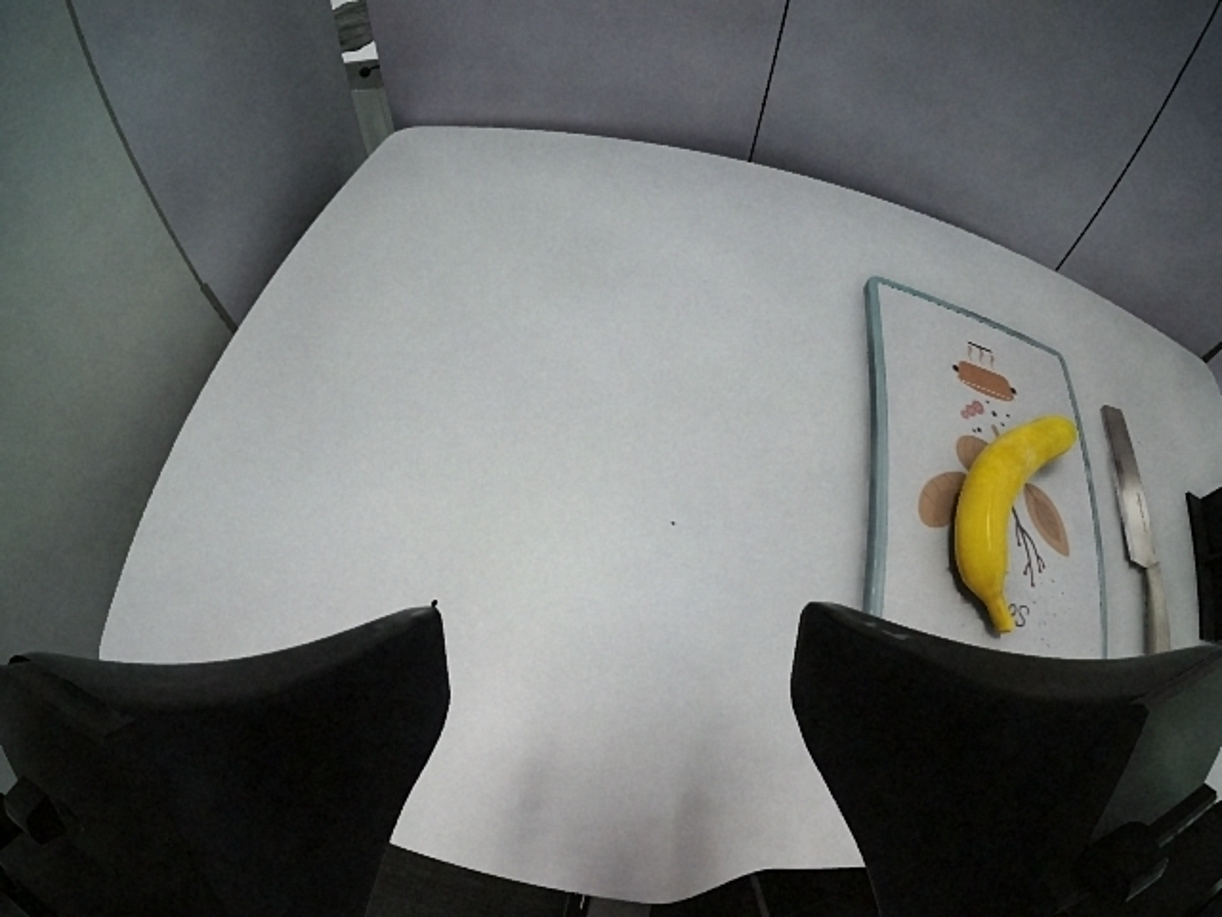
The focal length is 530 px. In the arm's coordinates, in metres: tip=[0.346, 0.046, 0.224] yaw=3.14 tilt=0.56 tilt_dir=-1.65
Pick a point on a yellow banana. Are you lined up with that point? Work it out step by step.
Yellow banana: at (984, 511)
Going straight down, the gripper lands at: (598, 682)
Gap right in the picture: about 0.221 m
Gap up in the picture: about 0.074 m
Picture right, in the arm's axes = (cos(yaw), sin(yaw)) = (cos(3.14), sin(3.14)) = (-1.000, 0.002)
Picture up, in the arm's axes = (-sin(yaw), cos(yaw)) = (-0.002, -1.000)
Move = gap right * picture right + gap up * picture up = 0.221 * (-1.000, 0.002) + 0.074 * (-0.002, -1.000) = (-0.221, -0.074) m
Target = tip + move = (0.346, 0.046) + (-0.221, -0.074) = (0.125, -0.028) m
Length of the move = sqrt((-0.221)^2 + (-0.074)^2) = 0.233 m
Lined up (within 0.02 m)? 0.233 >= 0.02, so no
